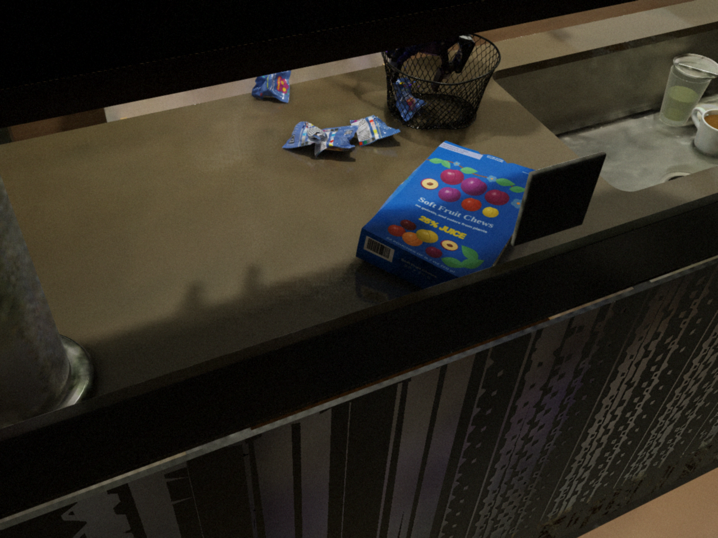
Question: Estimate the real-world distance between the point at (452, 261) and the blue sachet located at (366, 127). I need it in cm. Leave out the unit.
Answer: 36.7

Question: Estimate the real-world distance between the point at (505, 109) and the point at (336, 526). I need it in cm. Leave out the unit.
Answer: 75.5

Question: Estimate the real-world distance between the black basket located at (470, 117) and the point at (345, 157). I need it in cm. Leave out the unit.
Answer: 23.5

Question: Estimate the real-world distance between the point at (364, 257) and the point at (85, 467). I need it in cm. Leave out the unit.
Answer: 43.0

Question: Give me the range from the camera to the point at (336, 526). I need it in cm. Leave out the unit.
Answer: 112.0

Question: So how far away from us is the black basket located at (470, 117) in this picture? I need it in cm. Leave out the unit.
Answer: 124.5

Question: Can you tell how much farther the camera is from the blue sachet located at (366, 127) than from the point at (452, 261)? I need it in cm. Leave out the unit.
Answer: 27.1

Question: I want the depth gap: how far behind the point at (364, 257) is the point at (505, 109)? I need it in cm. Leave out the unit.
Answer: 31.2

